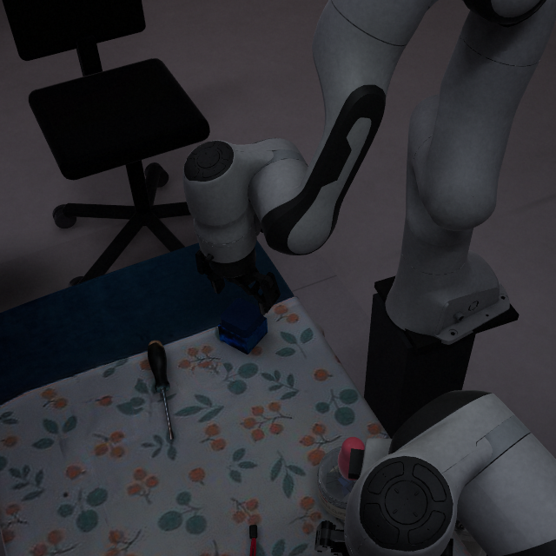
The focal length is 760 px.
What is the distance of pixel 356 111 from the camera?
0.908 meters

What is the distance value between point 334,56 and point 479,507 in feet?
1.797

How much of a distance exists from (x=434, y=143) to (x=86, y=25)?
1680 mm

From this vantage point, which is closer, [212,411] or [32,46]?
[212,411]

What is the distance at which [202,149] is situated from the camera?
1014 mm

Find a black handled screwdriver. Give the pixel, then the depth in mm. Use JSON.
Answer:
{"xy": [160, 379], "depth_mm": 1260}

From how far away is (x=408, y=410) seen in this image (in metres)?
1.475

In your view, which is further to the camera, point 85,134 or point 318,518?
point 85,134

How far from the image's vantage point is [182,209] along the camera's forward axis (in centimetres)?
254.9

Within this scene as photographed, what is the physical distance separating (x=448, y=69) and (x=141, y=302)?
0.706m

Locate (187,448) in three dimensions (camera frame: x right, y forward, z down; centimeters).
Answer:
(-14.4, 119.5, 27.0)

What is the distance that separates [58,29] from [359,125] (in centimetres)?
173.6

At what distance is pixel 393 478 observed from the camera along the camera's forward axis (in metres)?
0.579

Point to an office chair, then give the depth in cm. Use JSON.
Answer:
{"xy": [91, 129], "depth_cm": 224.1}

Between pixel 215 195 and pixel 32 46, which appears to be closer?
pixel 215 195

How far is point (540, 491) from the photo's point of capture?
1.943 ft

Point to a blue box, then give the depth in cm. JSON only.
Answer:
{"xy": [241, 330], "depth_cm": 128.4}

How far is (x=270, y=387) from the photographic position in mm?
1271

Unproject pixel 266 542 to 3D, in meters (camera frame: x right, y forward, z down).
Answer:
(-0.017, 1.084, 0.380)

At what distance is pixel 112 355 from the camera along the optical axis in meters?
1.330
